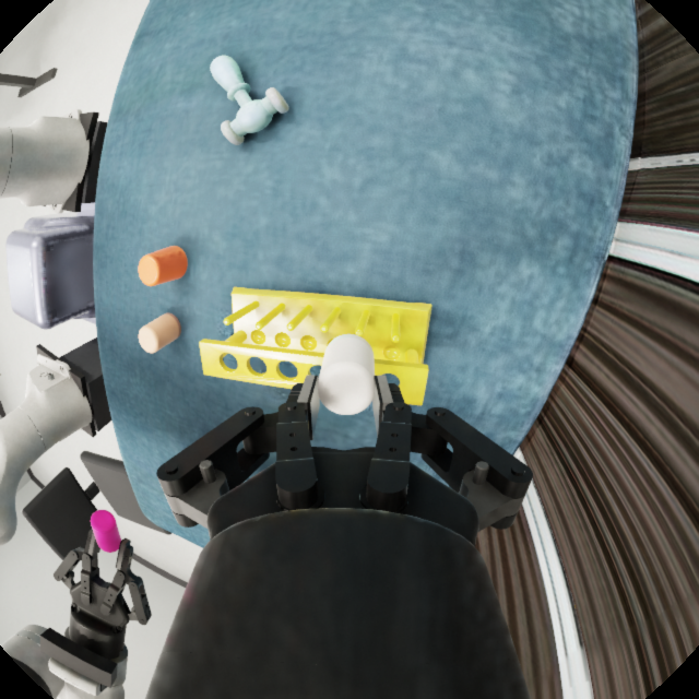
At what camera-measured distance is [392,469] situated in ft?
0.29

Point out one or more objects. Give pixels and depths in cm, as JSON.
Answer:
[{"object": "white cylinder", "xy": [356, 392], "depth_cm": 17.7}, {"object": "peach cylinder", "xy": [162, 334], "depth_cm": 35.9}, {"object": "toy hammer", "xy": [251, 119], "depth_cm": 25.5}, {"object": "yellow test tube rack", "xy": [301, 334], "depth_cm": 35.7}, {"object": "pink cup", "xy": [104, 518], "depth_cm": 22.4}]

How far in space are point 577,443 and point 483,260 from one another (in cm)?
35.3

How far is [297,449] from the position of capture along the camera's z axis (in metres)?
0.10

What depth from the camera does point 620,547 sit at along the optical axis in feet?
0.77

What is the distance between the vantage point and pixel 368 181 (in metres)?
0.30

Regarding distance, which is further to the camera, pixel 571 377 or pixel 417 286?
pixel 571 377

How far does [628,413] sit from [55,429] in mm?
959

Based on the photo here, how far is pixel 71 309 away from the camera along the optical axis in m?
0.50

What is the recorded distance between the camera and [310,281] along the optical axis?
347 mm

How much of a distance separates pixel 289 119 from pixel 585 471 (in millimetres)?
621

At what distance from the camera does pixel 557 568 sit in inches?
13.87

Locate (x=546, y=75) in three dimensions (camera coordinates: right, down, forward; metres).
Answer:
(0.222, -0.308, 0.208)

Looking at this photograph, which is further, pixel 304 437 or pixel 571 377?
pixel 571 377

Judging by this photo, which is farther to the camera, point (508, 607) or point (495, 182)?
point (508, 607)

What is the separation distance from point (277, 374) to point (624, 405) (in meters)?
0.43

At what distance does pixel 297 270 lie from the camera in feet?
1.13

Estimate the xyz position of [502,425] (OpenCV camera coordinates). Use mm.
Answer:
(205, 101, 379)
